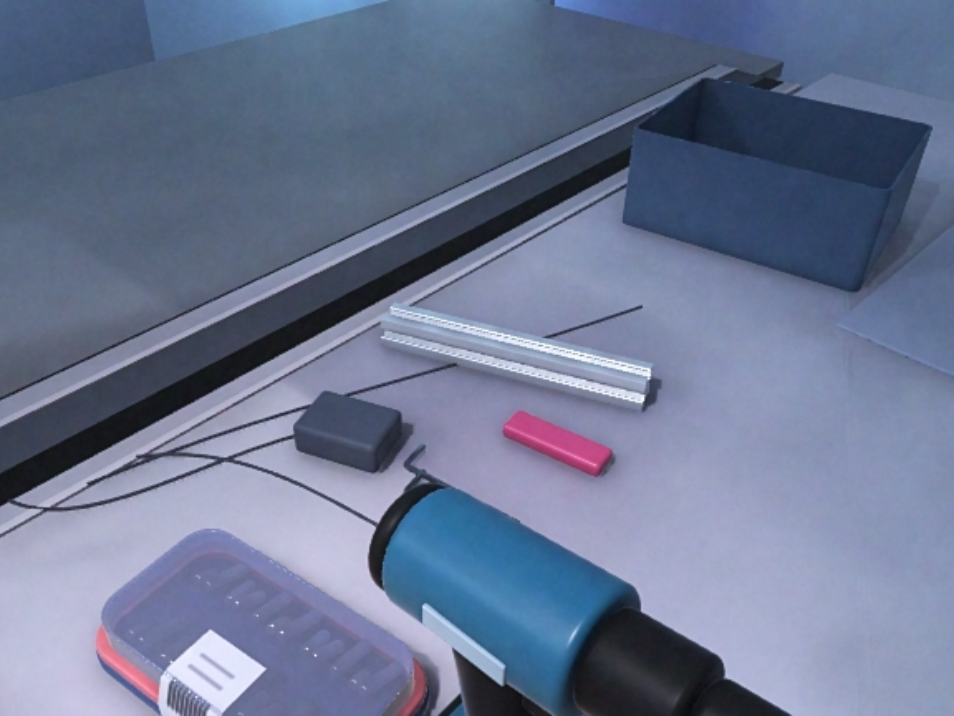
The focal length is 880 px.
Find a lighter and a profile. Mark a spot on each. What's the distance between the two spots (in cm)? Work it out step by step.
Lighter: pixel (530, 426), depth: about 68.4 cm
Profile: pixel (469, 350), depth: about 76.3 cm
Offset across the image: about 7.6 cm
Depth offset = 76.3 - 68.4 = 7.9 cm
Distance = sqrt(offset across the image^2 + depth offset^2) = sqrt(7.6^2 + 7.9^2) = 11.0 cm
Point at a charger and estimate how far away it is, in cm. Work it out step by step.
Pixel: (345, 428)
Opposite edges: (300, 416), (395, 445)
Apparent span = sqrt((395 - 300)^2 + (445 - 416)^2) = 99 px
Actual span: about 7.5 cm
Depth = focal length * actual span / apparent span = 880 * 7.5 / 99 = 66.7 cm
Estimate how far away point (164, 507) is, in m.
0.626
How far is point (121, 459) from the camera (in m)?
0.661
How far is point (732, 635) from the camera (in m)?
0.548
